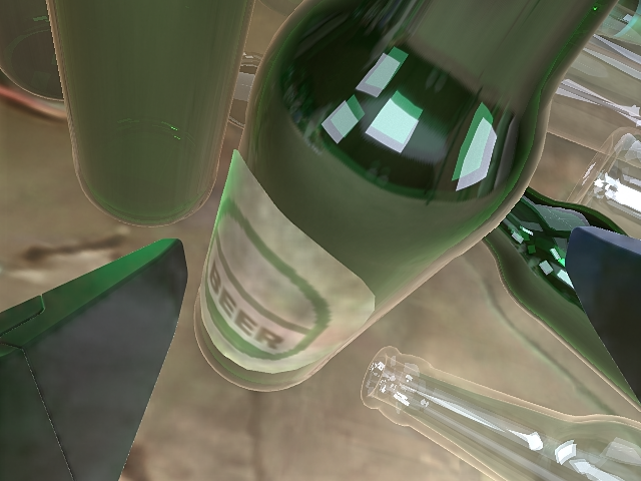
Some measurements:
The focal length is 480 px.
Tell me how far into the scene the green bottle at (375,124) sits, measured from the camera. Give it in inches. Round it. 3 in
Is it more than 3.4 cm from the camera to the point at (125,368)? yes
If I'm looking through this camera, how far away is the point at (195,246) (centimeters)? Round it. 24 cm
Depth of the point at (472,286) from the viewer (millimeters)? 282 mm
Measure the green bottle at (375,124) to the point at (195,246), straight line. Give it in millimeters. 174 mm
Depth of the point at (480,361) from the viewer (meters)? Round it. 0.26 m
